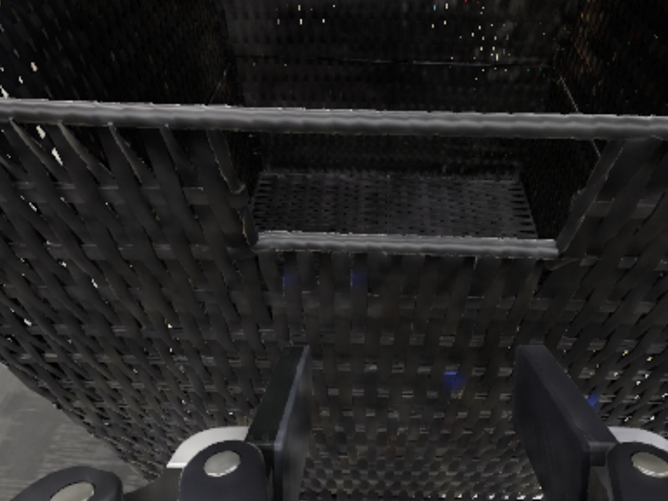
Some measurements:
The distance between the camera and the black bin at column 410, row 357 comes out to 174 mm.
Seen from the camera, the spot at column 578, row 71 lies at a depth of 337 mm.
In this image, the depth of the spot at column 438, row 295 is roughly 142 mm.
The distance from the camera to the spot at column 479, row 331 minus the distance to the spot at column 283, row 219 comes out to -336 mm.
